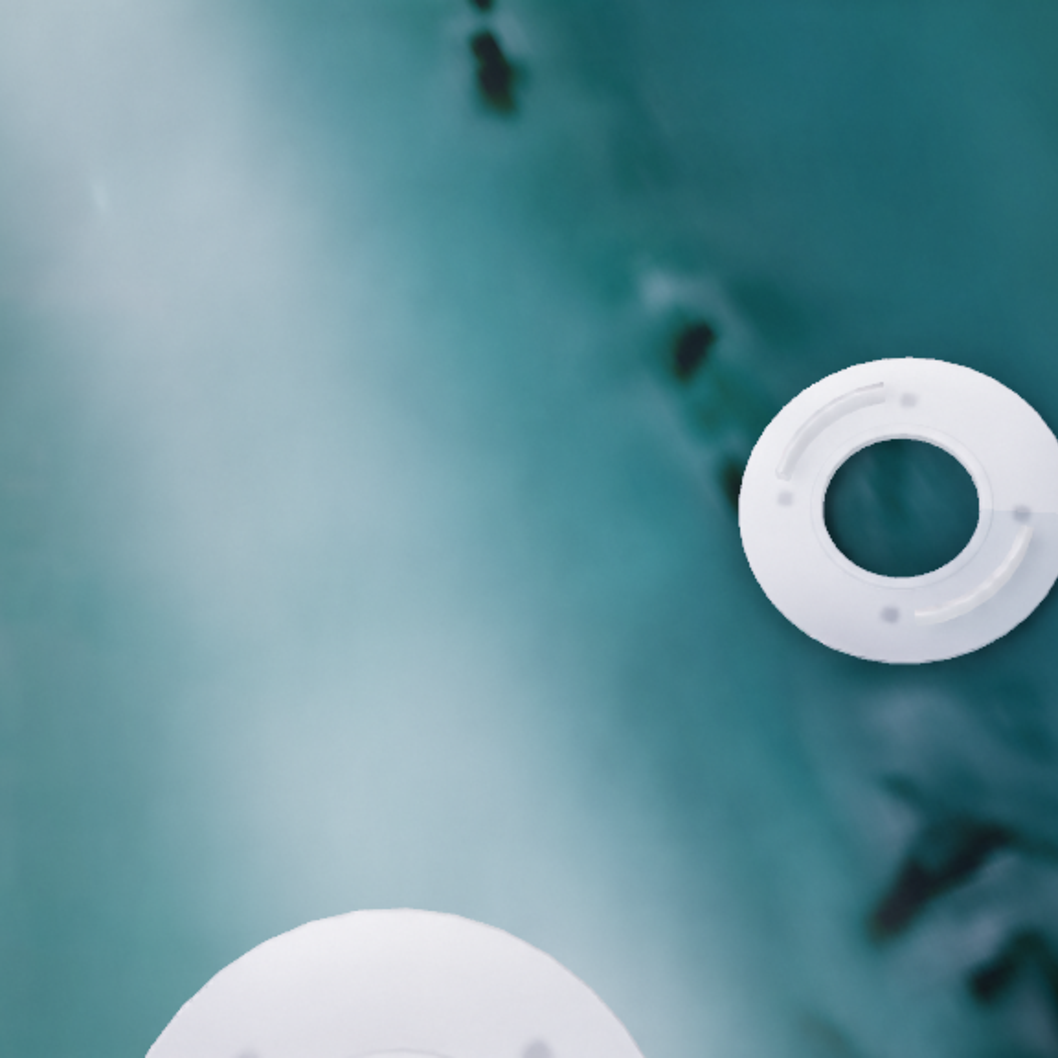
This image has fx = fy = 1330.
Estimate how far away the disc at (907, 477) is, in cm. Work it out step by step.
Actual size ≈ 4.6 cm
Endpoints: (907, 358), (907, 663)
Size in pixels = 663 - 358 = 305 px
Distance = focal length * actual size / size in pixels = 1330 * 4.6 / 305 = 20.1 cm
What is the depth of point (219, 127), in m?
0.260
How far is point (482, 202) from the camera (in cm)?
23.5
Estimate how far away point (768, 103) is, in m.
0.220
